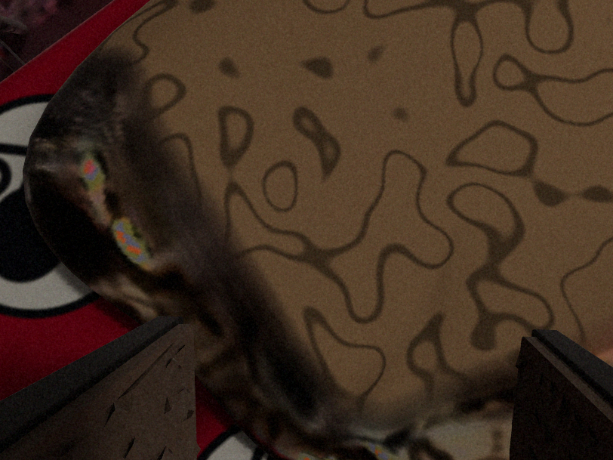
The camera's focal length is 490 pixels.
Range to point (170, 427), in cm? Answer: Roughly 7.1cm from the viewpoint.
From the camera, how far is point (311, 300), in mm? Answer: It's about 229mm away.
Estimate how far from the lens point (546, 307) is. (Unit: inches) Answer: Somewhere near 8.4in.
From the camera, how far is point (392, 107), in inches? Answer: Approximately 9.7in.
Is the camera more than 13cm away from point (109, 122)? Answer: Yes.
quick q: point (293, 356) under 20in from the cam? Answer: Yes.
